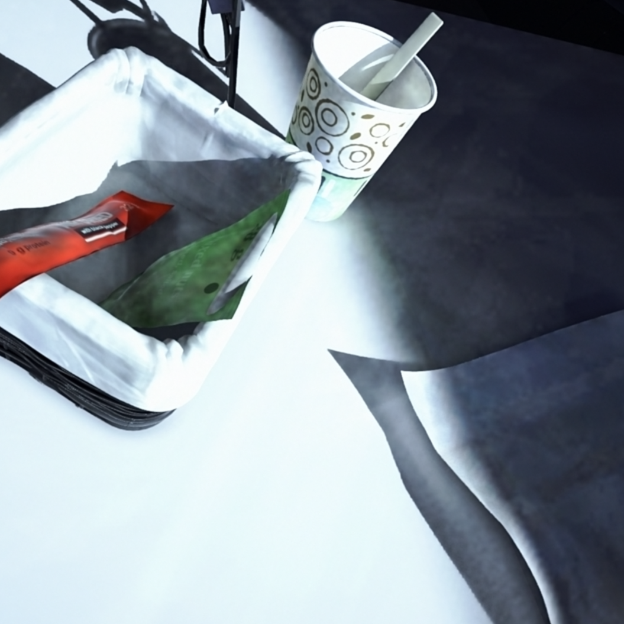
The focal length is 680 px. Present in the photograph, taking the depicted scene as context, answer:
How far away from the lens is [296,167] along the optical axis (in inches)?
15.22

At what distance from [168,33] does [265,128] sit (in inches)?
4.87

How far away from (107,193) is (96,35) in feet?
0.615

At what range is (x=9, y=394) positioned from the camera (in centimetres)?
33.5

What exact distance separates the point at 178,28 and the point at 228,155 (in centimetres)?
23.5

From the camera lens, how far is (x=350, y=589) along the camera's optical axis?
345 mm

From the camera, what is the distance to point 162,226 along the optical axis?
423mm

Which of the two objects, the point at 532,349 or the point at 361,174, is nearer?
the point at 361,174

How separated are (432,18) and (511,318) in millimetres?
222

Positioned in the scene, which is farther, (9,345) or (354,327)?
(354,327)

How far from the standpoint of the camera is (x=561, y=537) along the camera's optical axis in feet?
1.345

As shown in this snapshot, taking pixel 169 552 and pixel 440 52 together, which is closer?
pixel 169 552

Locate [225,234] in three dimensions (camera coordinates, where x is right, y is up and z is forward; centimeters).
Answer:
(-4.7, 4.2, 37.0)

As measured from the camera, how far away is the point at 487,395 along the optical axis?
455 millimetres

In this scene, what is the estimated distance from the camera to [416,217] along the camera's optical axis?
1.806 feet

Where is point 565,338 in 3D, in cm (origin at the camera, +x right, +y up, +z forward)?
(19.3, -2.0, 52.2)

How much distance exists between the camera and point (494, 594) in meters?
0.375
